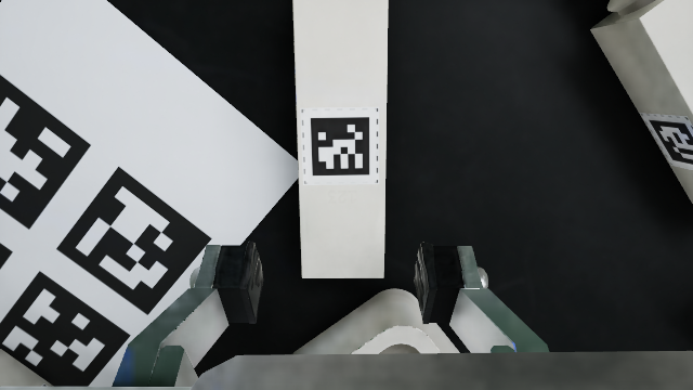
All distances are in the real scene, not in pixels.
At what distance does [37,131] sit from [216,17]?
86 millimetres

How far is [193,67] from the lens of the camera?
0.176 m

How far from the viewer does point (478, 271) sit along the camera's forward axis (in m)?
0.124

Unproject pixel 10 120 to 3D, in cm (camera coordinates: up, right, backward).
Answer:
(3.0, -13.5, -18.1)

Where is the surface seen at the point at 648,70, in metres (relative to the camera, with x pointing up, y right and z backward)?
(0.043, 0.104, -0.156)

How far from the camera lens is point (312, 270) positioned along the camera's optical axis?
16.3cm

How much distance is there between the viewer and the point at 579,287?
0.650 ft

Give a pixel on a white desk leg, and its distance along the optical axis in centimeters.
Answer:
(350, 87), 14.8 centimeters

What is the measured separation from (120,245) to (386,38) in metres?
0.140

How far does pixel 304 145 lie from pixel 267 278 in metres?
0.073

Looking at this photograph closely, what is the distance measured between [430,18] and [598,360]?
0.149m

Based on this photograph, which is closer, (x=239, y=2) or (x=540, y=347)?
(x=540, y=347)

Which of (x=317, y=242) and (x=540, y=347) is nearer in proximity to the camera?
(x=540, y=347)

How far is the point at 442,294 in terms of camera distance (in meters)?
0.122

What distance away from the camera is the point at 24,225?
19.1 centimetres

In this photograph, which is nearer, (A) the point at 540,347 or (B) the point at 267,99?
(A) the point at 540,347

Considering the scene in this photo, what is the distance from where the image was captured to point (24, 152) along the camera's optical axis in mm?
184

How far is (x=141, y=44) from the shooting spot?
0.174 m
